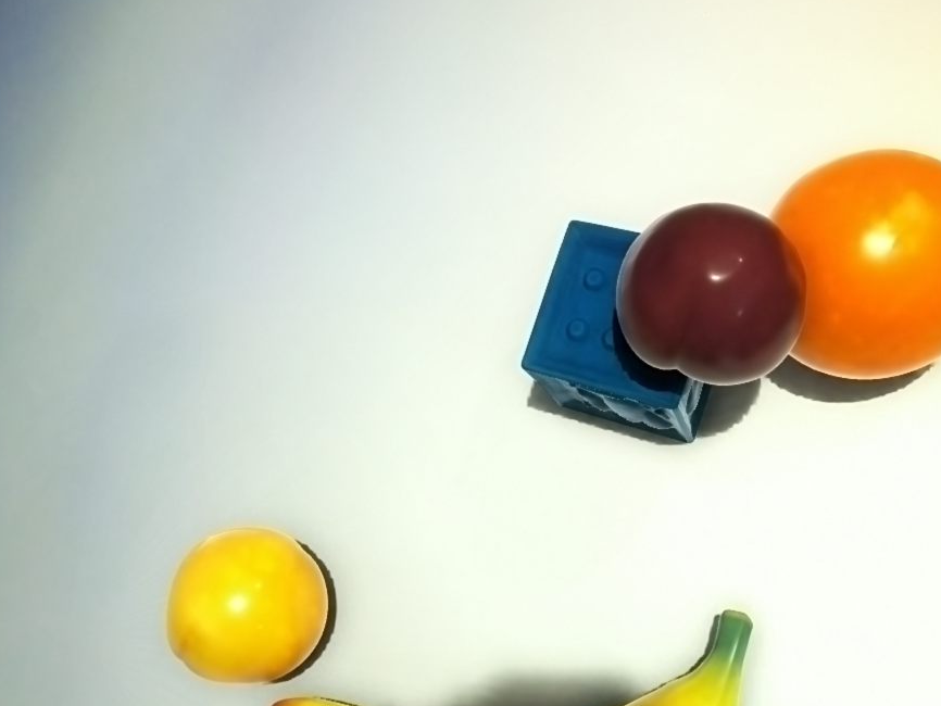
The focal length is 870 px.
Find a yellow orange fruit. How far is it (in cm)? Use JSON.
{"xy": [247, 623], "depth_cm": 30.6}
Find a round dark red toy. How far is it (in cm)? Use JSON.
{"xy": [678, 286], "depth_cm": 23.1}
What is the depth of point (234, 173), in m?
0.425
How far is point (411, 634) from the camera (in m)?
0.339
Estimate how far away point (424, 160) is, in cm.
38.9
